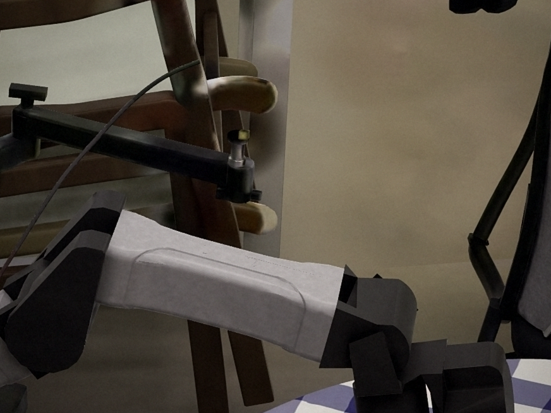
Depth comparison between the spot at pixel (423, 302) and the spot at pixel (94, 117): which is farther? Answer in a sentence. The farther one is the spot at pixel (423, 302).
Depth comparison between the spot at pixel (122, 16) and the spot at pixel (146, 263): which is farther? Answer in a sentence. The farther one is the spot at pixel (122, 16).
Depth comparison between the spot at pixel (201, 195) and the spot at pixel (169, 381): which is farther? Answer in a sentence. The farther one is the spot at pixel (169, 381).
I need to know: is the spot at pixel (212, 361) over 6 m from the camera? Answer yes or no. No
